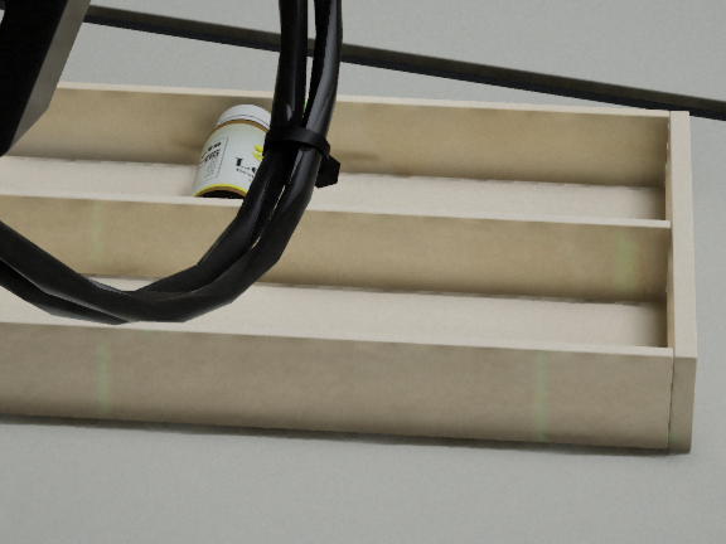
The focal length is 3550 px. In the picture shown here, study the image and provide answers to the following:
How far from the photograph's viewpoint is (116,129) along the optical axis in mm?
1087

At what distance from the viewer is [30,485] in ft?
2.953

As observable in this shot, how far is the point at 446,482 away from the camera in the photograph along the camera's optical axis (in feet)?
2.975

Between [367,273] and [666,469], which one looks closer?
[666,469]

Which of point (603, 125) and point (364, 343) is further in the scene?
point (603, 125)

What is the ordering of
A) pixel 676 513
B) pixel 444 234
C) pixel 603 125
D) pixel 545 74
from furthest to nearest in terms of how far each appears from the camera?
pixel 545 74 > pixel 603 125 > pixel 444 234 > pixel 676 513

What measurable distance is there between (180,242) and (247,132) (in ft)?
0.193

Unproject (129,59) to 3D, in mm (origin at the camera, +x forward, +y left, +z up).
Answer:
(1185, 78, 71)

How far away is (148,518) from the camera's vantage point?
34.86 inches

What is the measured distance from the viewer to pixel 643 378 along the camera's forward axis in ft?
3.013

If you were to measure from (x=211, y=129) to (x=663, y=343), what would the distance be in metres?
0.179

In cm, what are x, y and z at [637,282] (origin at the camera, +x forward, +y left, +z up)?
(100.1, -7.7, -0.3)

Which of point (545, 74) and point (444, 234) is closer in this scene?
point (444, 234)

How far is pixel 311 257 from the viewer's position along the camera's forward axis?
1.005 metres

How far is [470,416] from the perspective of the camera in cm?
92.6

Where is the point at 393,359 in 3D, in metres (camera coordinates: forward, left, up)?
(0.921, -0.008, -0.023)

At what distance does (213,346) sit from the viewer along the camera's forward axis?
924 mm

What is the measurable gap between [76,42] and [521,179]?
192mm

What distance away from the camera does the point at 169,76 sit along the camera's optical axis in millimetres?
1171

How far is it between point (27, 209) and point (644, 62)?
0.897ft

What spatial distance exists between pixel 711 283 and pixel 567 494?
143 millimetres

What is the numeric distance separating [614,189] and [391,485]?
0.670 ft

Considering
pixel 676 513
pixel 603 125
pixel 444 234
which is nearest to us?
pixel 676 513
